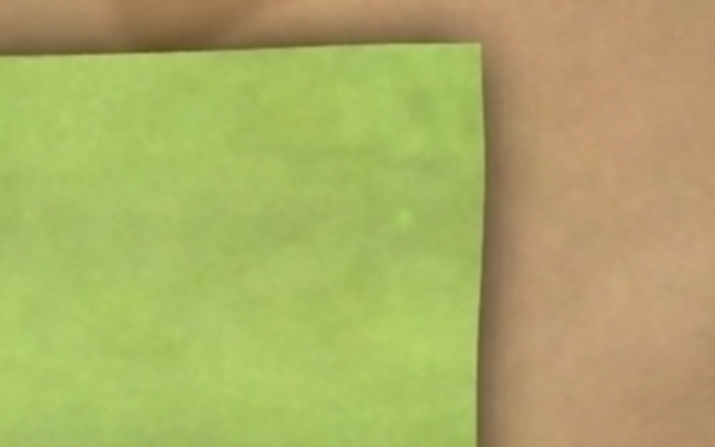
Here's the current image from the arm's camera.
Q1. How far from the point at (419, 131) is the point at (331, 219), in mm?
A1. 13 mm

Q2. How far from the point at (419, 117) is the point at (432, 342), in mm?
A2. 26 mm

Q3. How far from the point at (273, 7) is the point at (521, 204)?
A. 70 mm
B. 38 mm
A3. B

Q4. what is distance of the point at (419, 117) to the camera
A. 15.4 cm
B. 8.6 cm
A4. A

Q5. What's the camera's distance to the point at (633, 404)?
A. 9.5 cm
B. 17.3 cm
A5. B

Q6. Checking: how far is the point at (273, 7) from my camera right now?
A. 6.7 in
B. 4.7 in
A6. A

